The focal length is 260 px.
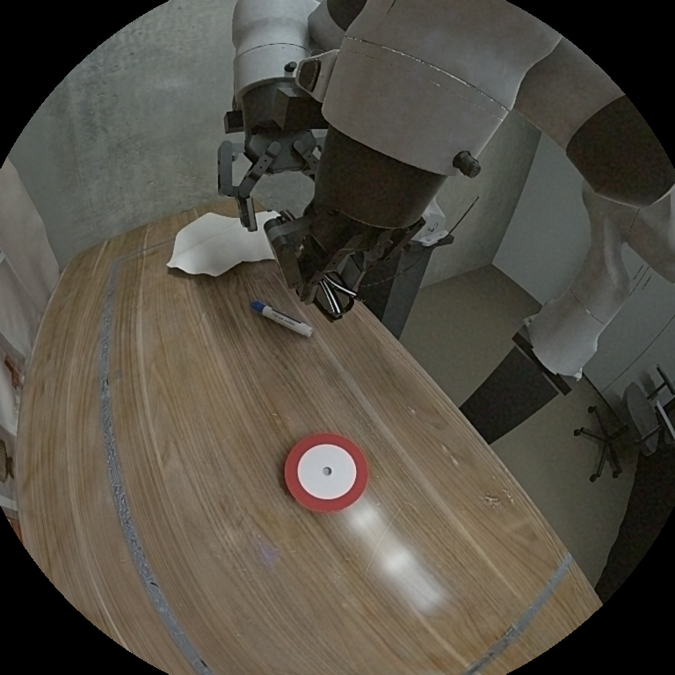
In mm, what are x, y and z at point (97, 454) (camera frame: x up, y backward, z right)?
(-163, -224, -333)

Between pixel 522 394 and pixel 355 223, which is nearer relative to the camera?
pixel 355 223

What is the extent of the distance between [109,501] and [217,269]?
17.25 inches

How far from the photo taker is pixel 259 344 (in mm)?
385

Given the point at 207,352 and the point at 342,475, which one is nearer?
the point at 342,475

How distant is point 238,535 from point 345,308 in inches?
10.65

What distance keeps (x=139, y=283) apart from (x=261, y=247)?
0.983 feet

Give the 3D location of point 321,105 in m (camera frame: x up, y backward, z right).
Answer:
(0.150, -0.120, -0.010)

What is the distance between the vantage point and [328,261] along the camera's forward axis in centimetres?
18.3

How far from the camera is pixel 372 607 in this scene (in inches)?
6.50

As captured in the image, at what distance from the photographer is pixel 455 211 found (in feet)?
5.087

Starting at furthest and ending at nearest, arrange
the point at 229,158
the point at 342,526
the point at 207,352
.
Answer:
the point at 207,352
the point at 342,526
the point at 229,158

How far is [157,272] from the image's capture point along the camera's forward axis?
19.26 inches

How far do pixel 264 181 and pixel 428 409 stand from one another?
3.051 ft

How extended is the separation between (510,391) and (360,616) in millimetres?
515

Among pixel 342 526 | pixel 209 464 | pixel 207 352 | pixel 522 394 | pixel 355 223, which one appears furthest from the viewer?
pixel 522 394

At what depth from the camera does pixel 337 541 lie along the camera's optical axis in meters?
0.218

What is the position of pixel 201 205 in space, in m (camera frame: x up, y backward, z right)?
(0.471, -0.756, -0.484)

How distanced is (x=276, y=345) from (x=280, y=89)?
0.331 metres

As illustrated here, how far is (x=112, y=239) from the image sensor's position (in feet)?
1.980

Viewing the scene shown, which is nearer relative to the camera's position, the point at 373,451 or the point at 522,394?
the point at 373,451

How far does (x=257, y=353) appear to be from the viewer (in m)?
0.373

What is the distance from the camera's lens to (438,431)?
316 mm
